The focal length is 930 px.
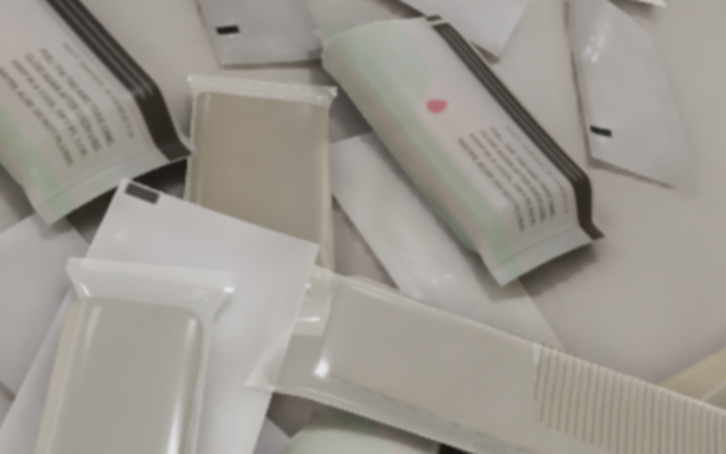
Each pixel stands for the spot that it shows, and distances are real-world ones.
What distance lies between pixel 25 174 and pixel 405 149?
0.320ft

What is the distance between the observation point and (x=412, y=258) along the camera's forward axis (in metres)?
0.239

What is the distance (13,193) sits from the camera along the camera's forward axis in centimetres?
21.8

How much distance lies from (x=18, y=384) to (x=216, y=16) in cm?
13.0

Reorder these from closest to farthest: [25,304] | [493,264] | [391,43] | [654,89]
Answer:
[25,304] < [493,264] < [391,43] < [654,89]

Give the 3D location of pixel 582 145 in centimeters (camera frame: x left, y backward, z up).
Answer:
(-6.7, -29.3, 2.5)

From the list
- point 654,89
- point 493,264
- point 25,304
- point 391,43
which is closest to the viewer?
point 25,304

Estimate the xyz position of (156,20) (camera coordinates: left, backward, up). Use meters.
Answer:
(0.059, -0.268, 0.059)

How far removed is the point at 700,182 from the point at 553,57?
62 mm

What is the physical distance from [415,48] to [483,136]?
0.110 feet

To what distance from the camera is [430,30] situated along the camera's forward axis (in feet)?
0.907

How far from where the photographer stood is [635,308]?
258 mm

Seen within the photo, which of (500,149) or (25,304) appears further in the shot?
(500,149)

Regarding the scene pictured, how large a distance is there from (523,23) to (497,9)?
0.013 metres

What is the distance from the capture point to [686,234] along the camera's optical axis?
0.283 metres

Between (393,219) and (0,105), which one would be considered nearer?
(0,105)

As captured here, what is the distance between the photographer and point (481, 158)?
247 millimetres

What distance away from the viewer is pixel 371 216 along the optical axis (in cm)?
24.4

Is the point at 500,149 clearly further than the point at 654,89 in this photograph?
No

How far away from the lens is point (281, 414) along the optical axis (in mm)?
205

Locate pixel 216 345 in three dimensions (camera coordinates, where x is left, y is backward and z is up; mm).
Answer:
(31, -197, -25)

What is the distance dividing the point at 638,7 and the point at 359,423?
8.43 inches

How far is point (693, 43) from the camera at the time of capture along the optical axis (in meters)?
0.346
